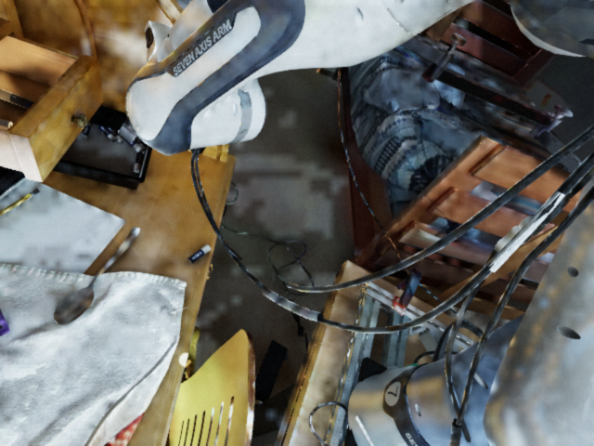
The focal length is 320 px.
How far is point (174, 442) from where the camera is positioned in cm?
70.0

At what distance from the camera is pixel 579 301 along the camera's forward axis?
0.24 m

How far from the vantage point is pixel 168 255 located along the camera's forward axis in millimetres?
619

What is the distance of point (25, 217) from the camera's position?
1.842 feet

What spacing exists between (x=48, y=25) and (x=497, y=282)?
1.86m

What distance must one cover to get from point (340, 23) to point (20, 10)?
61.4cm

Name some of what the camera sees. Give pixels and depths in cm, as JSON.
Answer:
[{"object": "white paper", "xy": [37, 230], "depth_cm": 55.7}, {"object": "silver spoon", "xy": [76, 308], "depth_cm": 50.9}]

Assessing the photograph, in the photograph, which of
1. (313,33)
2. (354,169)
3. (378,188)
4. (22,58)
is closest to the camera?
(313,33)

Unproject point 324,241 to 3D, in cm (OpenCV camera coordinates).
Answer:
(15.3, 10.1, 181.9)

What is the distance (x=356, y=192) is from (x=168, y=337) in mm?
1586

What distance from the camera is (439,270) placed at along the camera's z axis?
1528mm

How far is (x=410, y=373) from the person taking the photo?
0.46m

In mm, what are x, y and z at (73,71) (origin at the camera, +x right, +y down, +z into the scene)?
(-327, -222, 476)

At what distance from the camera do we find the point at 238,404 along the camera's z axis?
50.7 cm

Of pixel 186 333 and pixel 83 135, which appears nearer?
pixel 186 333

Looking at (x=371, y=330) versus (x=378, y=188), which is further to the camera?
(x=378, y=188)

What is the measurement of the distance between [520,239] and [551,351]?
0.418 ft

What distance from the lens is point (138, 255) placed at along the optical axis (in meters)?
0.60
